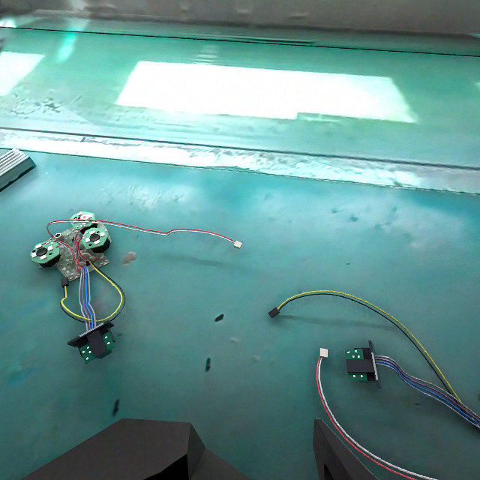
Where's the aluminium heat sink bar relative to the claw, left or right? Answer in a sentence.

That's left.

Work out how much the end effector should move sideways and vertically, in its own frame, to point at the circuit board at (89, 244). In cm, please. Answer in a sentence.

To center the circuit board at (89, 244) on the tool axis, the gripper moves 11.2 cm left and 5.8 cm up.

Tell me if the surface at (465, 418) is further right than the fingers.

yep

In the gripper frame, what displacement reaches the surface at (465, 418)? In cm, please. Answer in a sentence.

The fingertips will meet the surface at (465, 418) after a gripper-frame move of 13.5 cm right, 2.8 cm down and 3.2 cm forward.

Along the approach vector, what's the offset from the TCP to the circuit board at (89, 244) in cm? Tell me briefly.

Roughly 10.7 cm.

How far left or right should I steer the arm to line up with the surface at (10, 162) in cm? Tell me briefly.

Something like 21.8 cm left.

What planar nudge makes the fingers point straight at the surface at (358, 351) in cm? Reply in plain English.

Needs 7.7 cm right and 0.5 cm up to point at the surface at (358, 351).

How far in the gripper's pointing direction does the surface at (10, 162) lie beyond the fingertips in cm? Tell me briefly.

About 17.5 cm, forward only.

